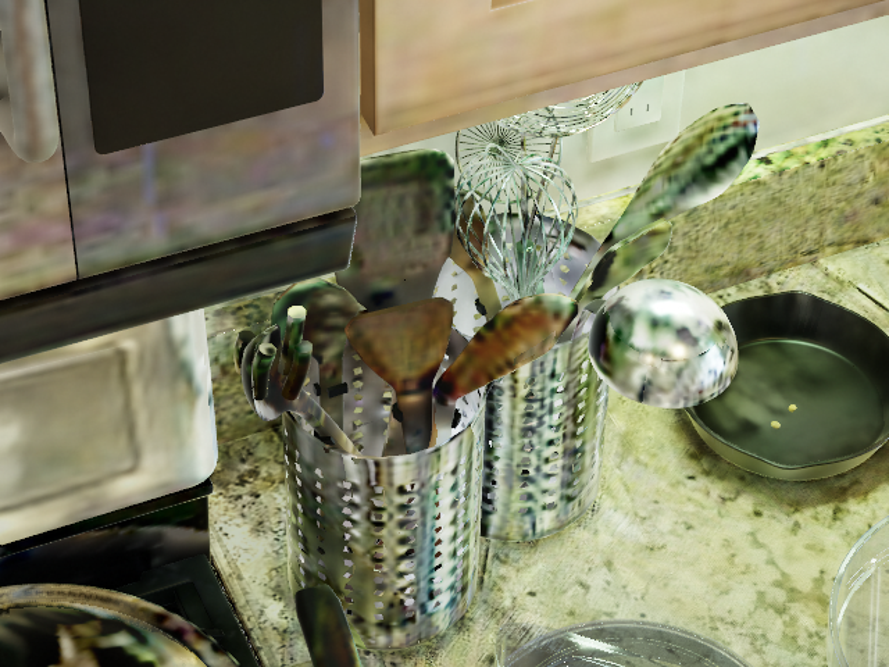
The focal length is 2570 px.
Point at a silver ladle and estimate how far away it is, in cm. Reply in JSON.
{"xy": [667, 318], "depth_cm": 145.1}
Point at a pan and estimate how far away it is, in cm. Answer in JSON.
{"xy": [317, 626], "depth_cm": 142.8}
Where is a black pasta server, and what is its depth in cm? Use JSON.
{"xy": [279, 392], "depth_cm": 141.9}
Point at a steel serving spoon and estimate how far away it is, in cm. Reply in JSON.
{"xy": [688, 163], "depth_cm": 153.2}
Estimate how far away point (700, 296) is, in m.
1.472
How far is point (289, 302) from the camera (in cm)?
144.2
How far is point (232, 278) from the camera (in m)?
1.085
